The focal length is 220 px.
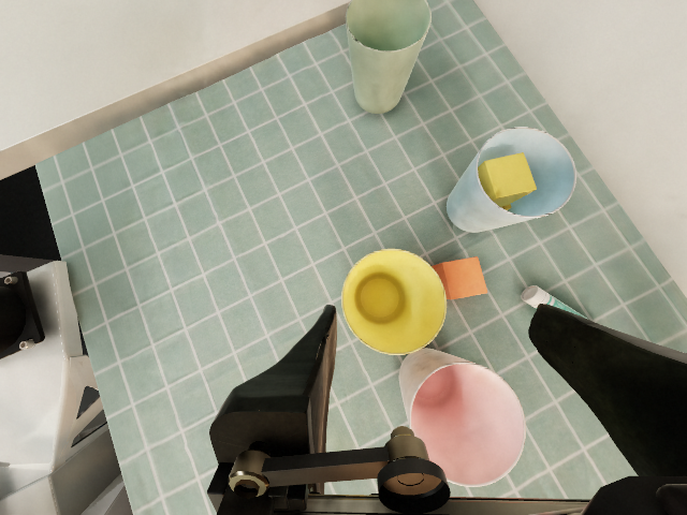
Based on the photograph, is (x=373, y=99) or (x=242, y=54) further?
(x=242, y=54)

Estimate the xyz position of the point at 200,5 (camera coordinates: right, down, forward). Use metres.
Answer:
(-0.201, -0.354, 0.315)

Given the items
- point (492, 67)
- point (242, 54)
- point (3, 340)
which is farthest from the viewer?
point (242, 54)

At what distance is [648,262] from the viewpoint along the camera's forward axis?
0.239 meters

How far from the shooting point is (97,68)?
30.5 centimetres

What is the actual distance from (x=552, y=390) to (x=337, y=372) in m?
0.216

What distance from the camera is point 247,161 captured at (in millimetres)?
275

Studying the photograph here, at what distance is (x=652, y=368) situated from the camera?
0.235 ft

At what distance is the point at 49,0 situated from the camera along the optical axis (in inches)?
12.82

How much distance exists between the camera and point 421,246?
250 millimetres

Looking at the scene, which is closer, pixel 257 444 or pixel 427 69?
pixel 257 444

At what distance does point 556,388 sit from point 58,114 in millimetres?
675

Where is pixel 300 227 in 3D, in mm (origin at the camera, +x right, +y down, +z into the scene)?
(-50, -34, 260)

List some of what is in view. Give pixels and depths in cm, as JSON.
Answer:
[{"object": "yellow cup", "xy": [380, 300], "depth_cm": 24.0}, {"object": "pink cup", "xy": [435, 390], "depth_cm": 22.5}, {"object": "green cup", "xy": [378, 61], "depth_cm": 20.4}]

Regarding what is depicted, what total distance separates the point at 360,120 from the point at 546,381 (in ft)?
1.154

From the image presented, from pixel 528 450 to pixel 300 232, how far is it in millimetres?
318

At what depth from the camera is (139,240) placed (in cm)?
26.4

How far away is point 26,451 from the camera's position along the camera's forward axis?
0.286m
